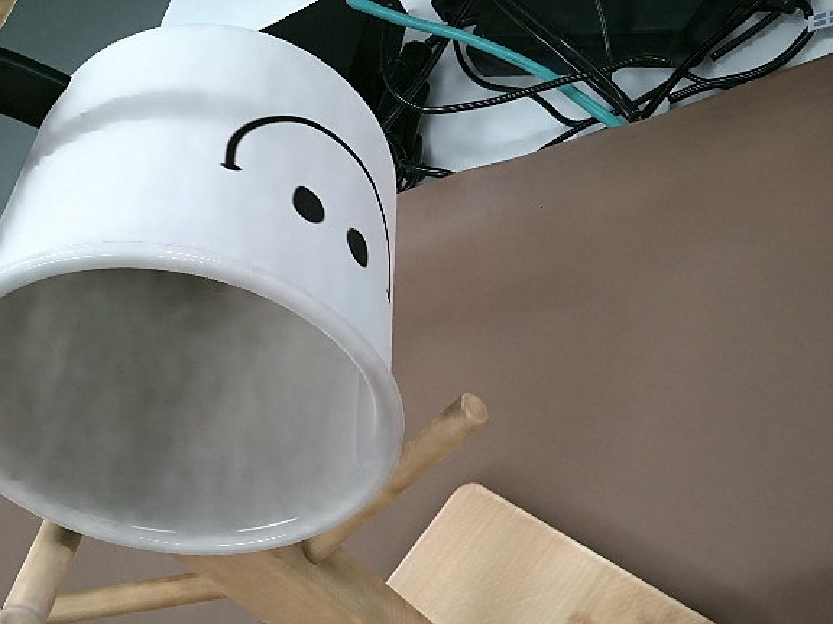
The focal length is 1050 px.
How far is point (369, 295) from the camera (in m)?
0.21
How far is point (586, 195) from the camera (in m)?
0.57
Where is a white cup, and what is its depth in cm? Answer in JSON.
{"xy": [255, 289], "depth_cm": 18.2}
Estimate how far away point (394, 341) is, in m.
0.59
